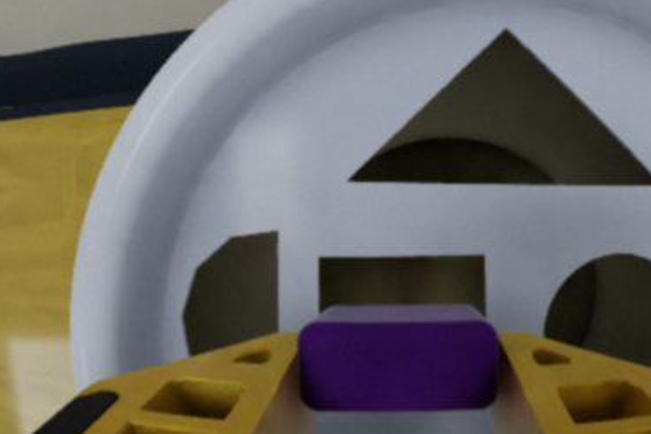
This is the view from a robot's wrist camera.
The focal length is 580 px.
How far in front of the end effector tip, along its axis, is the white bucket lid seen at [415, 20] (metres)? 0.056 m
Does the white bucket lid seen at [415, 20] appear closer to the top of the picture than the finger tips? yes
